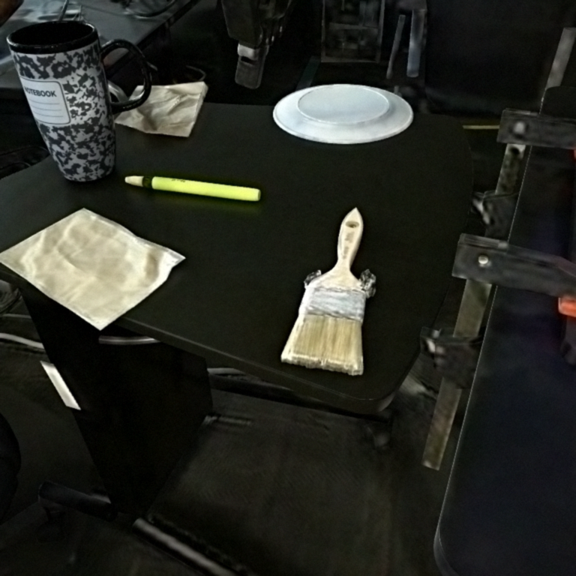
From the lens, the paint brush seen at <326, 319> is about 18.1 inches away.
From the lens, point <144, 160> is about 27.5 inches away.
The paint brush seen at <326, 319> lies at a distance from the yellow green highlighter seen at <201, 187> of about 9.7 inches.
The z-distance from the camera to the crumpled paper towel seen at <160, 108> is 31.5 inches.
